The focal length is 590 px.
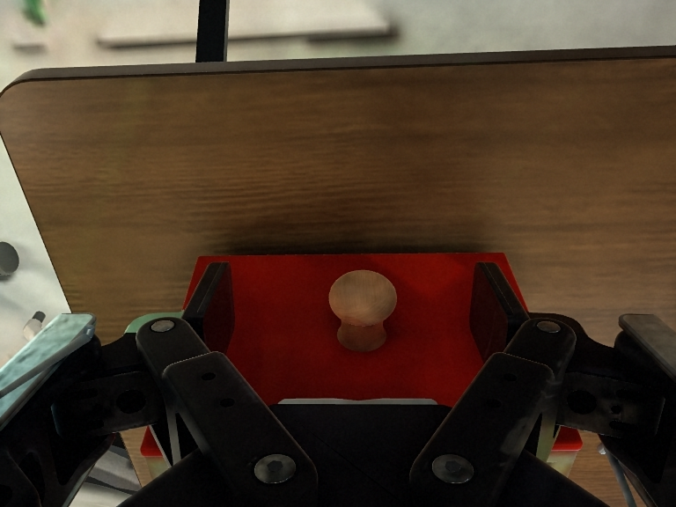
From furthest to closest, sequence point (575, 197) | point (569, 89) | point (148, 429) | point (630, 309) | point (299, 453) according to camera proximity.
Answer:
point (630, 309) > point (575, 197) > point (569, 89) > point (148, 429) > point (299, 453)

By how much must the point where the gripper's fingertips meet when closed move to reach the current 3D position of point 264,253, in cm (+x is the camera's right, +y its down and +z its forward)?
(-3.3, -0.9, 5.0)

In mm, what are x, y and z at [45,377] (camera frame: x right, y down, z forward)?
(-54, 23, 108)

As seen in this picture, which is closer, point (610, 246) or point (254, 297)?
point (254, 297)

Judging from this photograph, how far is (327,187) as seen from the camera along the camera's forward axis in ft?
0.71

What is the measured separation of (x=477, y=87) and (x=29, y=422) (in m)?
0.16

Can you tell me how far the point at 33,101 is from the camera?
0.20 meters

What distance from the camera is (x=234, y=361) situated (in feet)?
0.58

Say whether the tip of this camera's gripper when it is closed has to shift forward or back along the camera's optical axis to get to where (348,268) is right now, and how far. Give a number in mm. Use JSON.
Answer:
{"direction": "forward", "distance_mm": 31}

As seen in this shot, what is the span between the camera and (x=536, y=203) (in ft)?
0.73

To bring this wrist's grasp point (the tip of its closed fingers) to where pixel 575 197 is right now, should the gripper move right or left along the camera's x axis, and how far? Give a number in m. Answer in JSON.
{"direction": "right", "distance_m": 0.084}

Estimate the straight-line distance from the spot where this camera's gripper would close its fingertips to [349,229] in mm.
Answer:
47

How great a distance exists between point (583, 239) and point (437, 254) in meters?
0.06

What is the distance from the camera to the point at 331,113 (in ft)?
0.65

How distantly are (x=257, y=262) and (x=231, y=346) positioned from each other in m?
0.04

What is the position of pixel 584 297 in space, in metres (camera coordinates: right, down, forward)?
(0.104, 0.018, 0.249)

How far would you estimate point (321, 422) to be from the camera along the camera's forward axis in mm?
103

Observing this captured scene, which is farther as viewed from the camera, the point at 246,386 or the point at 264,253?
the point at 264,253

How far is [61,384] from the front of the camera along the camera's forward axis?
4.48 inches

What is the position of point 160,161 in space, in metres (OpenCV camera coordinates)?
(-0.063, -0.033, 0.209)

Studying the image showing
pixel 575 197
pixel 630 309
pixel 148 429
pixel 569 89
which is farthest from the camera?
pixel 630 309

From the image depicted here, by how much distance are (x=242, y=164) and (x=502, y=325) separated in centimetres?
11.1

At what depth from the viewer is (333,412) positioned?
0.347ft

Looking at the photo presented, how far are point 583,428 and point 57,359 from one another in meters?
0.11

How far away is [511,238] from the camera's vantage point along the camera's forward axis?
0.757ft

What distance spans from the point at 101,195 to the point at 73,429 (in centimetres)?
11.3

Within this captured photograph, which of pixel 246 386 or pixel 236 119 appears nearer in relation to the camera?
pixel 246 386
